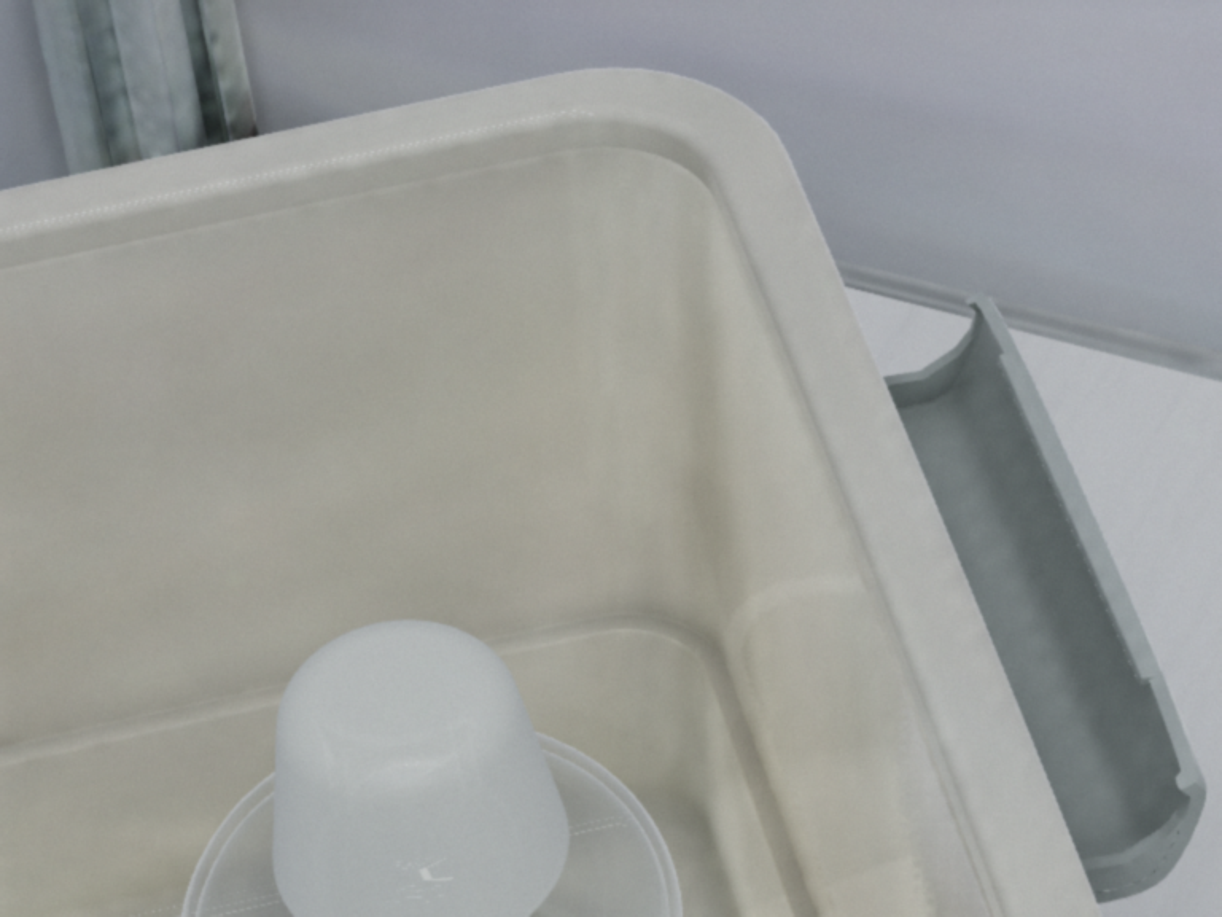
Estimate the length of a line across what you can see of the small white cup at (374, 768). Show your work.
True size ≈ 4.1 cm
Edge pixels: (275, 768), (548, 768)
Size in the image = 548 - 275 = 273 px
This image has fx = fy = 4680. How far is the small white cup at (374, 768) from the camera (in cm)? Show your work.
Depth = focal length × true size / size in the image = 4680 × 4.1 / 273 = 70.3 cm
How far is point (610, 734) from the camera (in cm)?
78.5
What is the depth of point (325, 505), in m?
0.746
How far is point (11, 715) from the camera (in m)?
0.759
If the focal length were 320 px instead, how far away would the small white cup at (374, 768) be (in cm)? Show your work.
Depth = focal length × true size / size in the image = 320 × 4.1 / 273 = 4.8 cm
